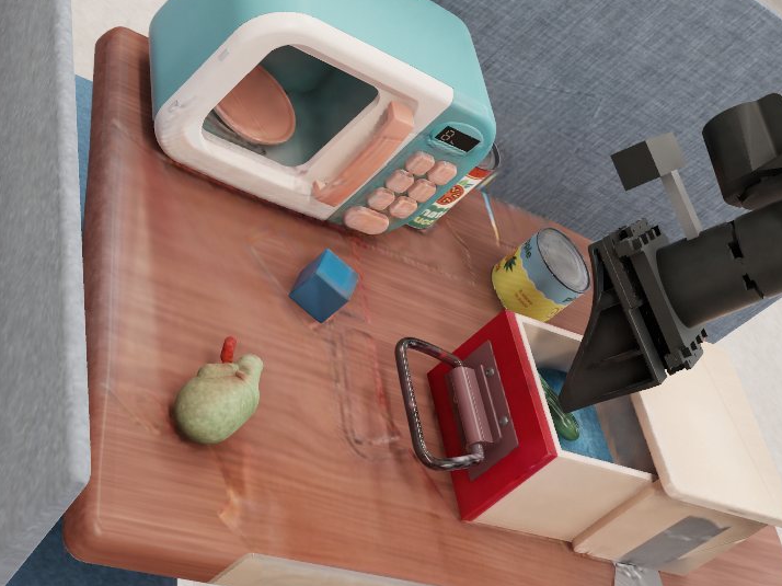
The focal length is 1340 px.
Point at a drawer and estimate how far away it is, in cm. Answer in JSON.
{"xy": [517, 481], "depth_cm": 87.3}
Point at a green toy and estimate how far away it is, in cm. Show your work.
Location: (231, 388)
Endpoints: (197, 374), (247, 420)
Size in the image = sqrt((247 - 197)**2 + (420 - 374)**2) = 68 px
True size ~ 4.0 cm
Depth = focal length * true size / size in the image = 1340 * 4.0 / 68 = 78.8 cm
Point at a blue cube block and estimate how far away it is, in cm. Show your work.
Location: (333, 286)
Endpoints: (304, 309), (344, 263)
Size in the image = sqrt((344 - 304)**2 + (309 - 263)**2) = 61 px
True size ~ 4.2 cm
Depth = focal length * true size / size in the image = 1340 * 4.2 / 61 = 92.3 cm
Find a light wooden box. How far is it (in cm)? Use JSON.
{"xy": [693, 503], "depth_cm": 92.0}
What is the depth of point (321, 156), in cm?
93.7
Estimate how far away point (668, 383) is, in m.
0.989
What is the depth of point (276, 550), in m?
0.766
